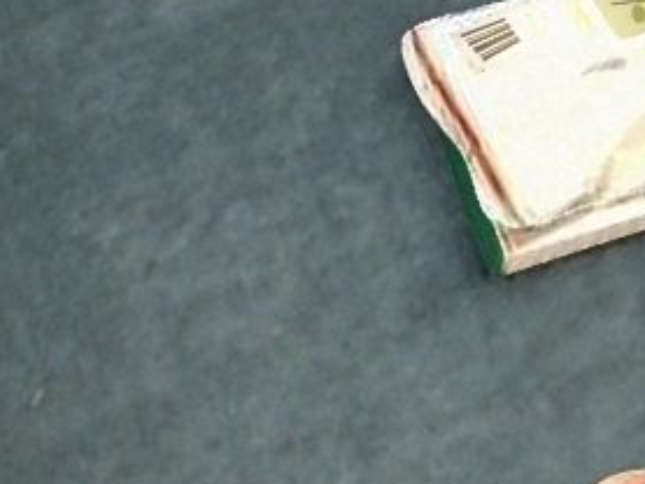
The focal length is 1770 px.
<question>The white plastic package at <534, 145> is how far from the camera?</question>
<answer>Approx. 747 mm</answer>
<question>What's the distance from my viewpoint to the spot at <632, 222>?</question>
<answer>Approx. 750 mm</answer>
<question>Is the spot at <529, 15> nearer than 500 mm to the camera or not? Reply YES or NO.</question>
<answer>NO</answer>
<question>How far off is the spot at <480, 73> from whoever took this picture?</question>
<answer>Approx. 761 mm</answer>
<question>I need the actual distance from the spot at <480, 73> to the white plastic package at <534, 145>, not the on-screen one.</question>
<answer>Approx. 41 mm</answer>
